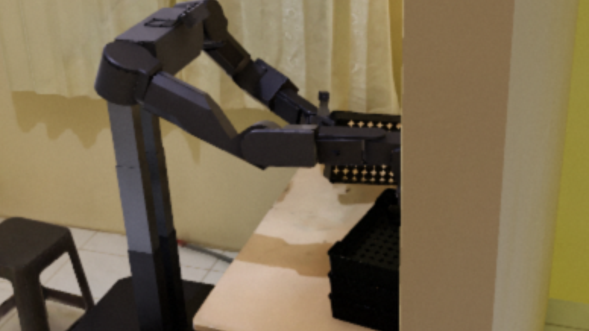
| range to the dark brown plastic stool seen at (25,243) (metres) | 2.8 |
| far object the crate seen at (342,257) vs point (433,226) | crate seen at (342,257) |
| the dark brown plastic stool seen at (25,243) → the crate seen at (342,257) length (metres) | 1.3 |
| lens-to-point (225,257) distance (metres) | 3.5 |
| distance between point (360,307) and point (135,185) (metres) | 0.8 |
| camera range to point (157,32) (metres) | 2.1 |
| measured depth of point (360,307) (metres) | 1.9 |
| viewer distance to point (460,328) (metres) | 1.1 |
